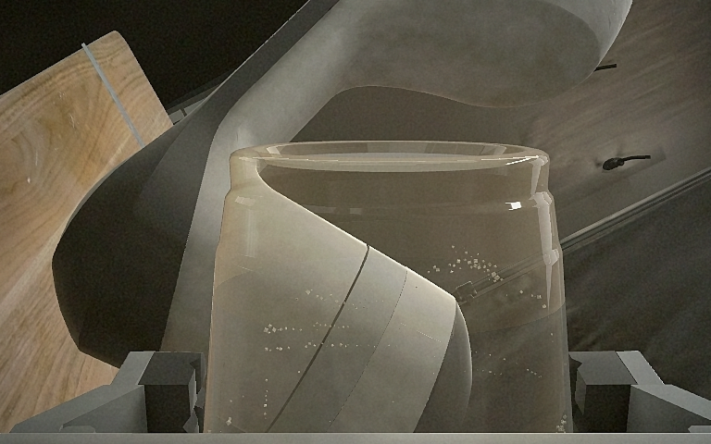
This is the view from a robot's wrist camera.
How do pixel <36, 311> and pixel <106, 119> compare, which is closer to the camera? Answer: pixel <36, 311>
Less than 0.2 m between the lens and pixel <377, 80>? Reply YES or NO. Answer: NO
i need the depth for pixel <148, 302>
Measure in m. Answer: 0.322
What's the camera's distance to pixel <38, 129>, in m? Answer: 0.748
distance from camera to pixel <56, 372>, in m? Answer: 0.579
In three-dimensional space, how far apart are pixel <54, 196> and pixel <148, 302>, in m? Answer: 0.431
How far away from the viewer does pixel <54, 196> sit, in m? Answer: 0.712
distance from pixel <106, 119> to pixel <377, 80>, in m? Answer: 0.576
